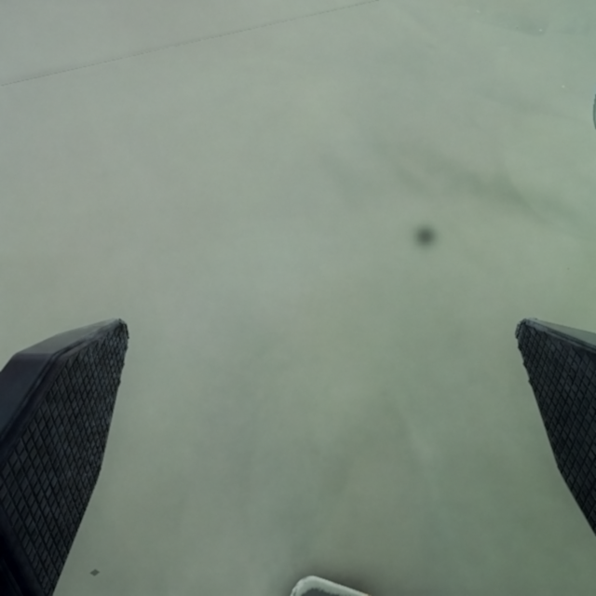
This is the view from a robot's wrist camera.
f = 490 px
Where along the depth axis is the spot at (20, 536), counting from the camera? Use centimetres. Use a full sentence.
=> The camera sees the spot at (20, 536) at a depth of 6.1 cm.
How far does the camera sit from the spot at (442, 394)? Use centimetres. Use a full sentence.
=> In this image, the depth of the spot at (442, 394) is roughly 14.5 cm.
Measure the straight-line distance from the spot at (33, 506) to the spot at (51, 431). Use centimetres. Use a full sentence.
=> The actual distance between the spot at (33, 506) and the spot at (51, 431) is close to 1.0 cm.
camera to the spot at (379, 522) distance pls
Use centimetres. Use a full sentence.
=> From the viewpoint of this photo, the spot at (379, 522) is 12.5 cm away.
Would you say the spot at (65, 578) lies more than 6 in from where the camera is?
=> no
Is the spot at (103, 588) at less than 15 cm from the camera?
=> yes
